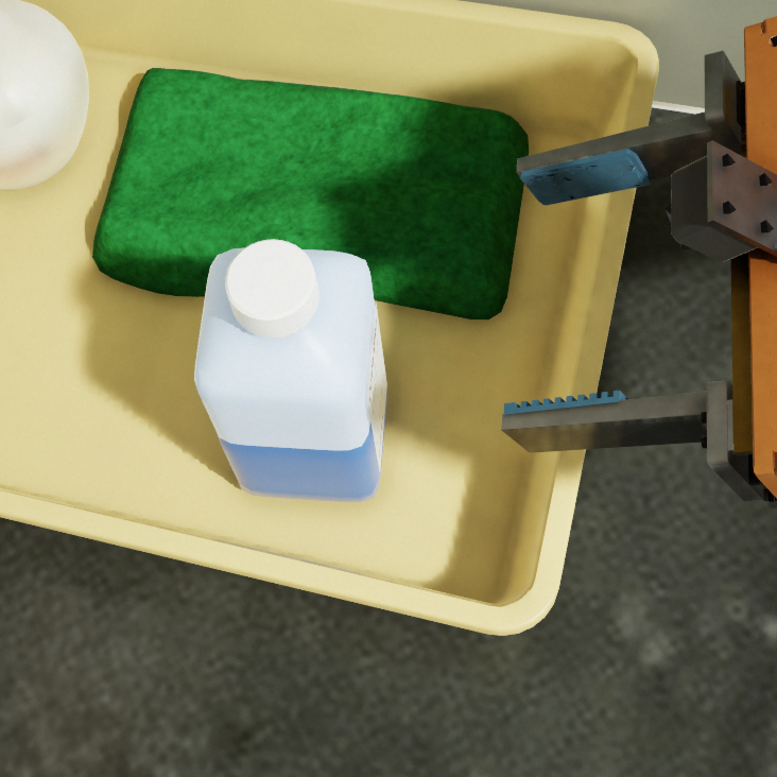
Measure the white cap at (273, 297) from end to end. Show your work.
True size ~ 3.6 cm
Edge pixels: (260, 241), (283, 336)
Apparent size = sqrt((283 - 260)**2 + (336 - 241)**2) = 98 px
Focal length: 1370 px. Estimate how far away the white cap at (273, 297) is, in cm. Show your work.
Distance from the camera = focal length * true size / apparent size = 1370 * 3.6 / 98 = 50.3 cm
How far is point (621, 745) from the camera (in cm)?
57.5
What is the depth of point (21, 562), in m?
0.642
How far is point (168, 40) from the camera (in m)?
0.733
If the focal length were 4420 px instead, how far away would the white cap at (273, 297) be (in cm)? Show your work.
Distance from the camera = focal length * true size / apparent size = 4420 * 3.6 / 98 = 162.4 cm
